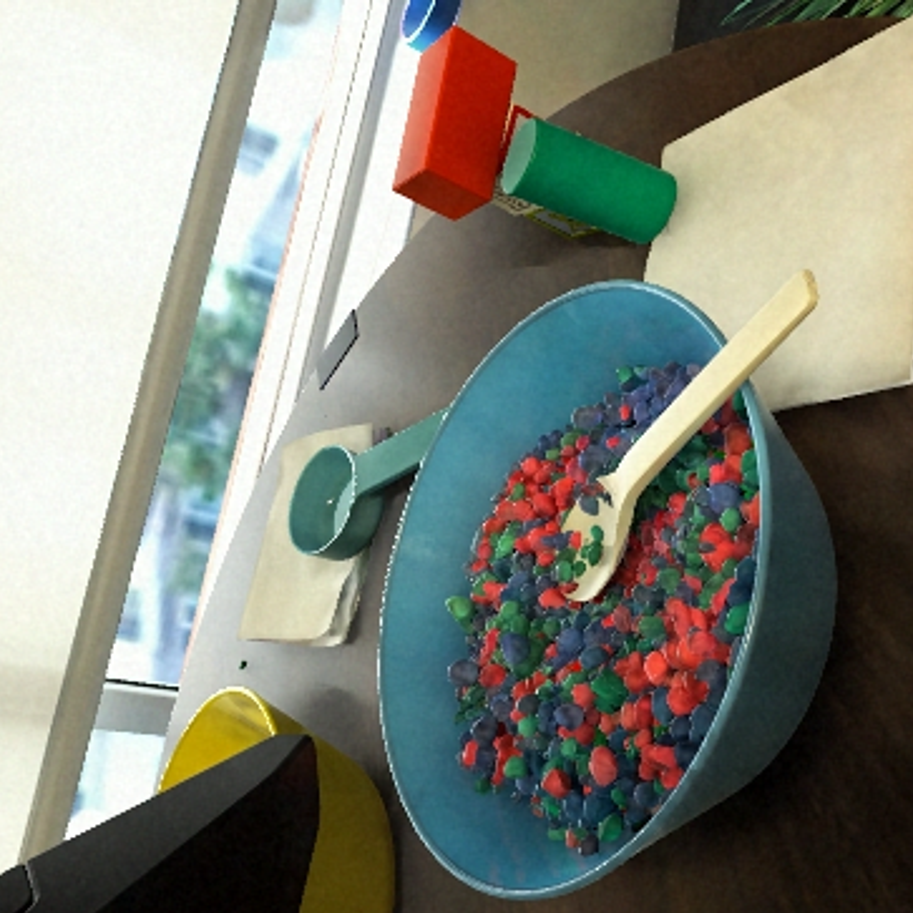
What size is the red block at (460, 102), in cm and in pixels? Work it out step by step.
Physical size ≈ 6.7 cm
Endpoints: (437, 213), (475, 35)
Size in the image = sqrt((475 - 437)^2 + (213 - 35)^2) = 182 px
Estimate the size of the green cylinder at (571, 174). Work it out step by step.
Physical size ≈ 6.5 cm
Endpoints: (508, 150), (671, 212)
Size in the image = sqrt((671 - 508)^2 + (212 - 150)^2) = 174 px
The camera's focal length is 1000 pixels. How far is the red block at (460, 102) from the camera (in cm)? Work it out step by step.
Distance = focal length * physical size / size in the image = 1000 * 6.7 / 182 = 36.8 cm
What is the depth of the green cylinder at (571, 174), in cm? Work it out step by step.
Distance = focal length * physical size / size in the image = 1000 * 6.5 / 174 = 37.4 cm
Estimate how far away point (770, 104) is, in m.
0.351
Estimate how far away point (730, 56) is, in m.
0.381
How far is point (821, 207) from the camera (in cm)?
31.8
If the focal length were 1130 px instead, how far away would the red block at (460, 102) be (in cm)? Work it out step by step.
Distance = focal length * physical size / size in the image = 1130 * 6.7 / 182 = 41.6 cm
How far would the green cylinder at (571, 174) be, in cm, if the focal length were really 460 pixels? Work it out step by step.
Distance = focal length * physical size / size in the image = 460 * 6.5 / 174 = 17.2 cm
